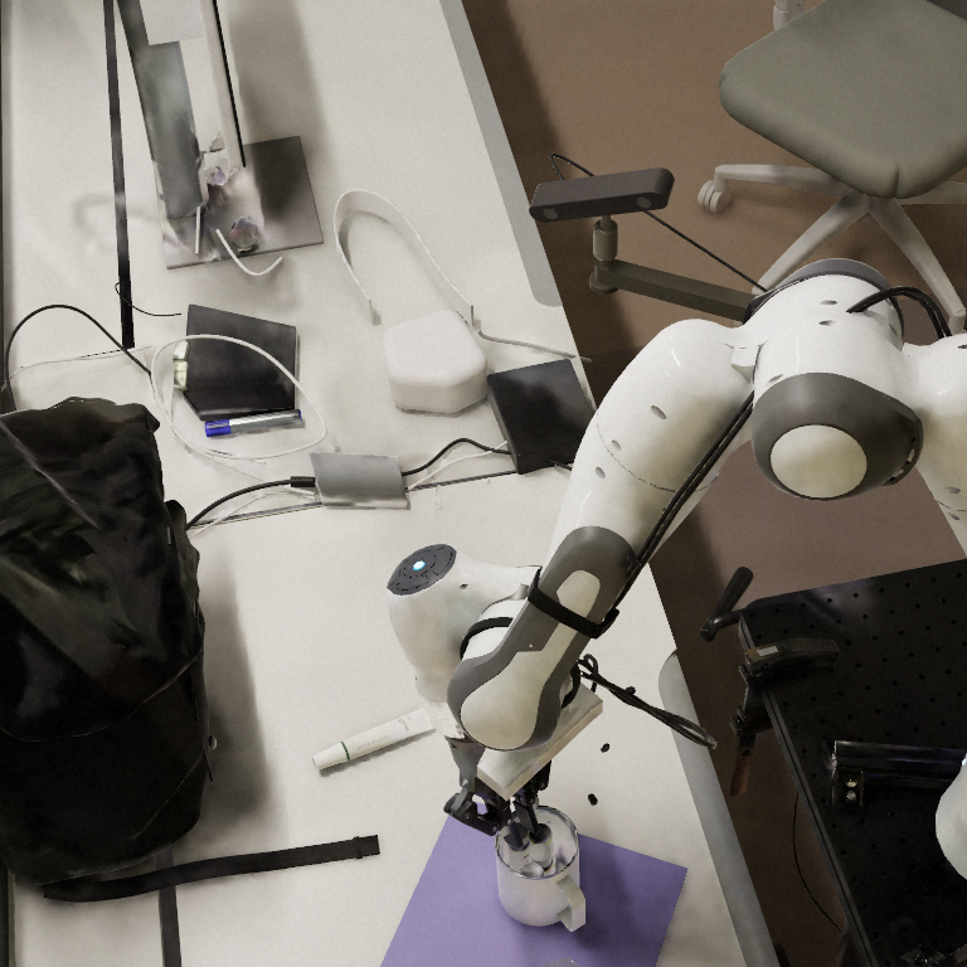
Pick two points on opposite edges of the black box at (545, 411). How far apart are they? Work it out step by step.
True size ~ 11.8 cm
Endpoints: (498, 426), (586, 400)
Apparent size = sqrt((586 - 498)**2 + (426 - 400)**2) = 92 px
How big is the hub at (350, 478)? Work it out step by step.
True size ~ 11.0 cm
Endpoints: (316, 478), (402, 480)
Apparent size = sqrt((402 - 316)**2 + (480 - 478)**2) = 86 px
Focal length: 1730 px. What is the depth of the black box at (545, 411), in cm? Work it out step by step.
Depth = focal length * true size / apparent size = 1730 * 11.8 / 92 = 221.9 cm
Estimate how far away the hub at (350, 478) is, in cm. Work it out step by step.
Depth = focal length * true size / apparent size = 1730 * 11.0 / 86 = 221.3 cm
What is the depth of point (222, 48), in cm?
223.8
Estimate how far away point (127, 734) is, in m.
1.721
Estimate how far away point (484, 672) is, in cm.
144.8
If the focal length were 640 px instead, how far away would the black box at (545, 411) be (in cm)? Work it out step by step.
Depth = focal length * true size / apparent size = 640 * 11.8 / 92 = 82.1 cm
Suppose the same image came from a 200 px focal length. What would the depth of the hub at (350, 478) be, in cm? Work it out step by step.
Depth = focal length * true size / apparent size = 200 * 11.0 / 86 = 25.6 cm
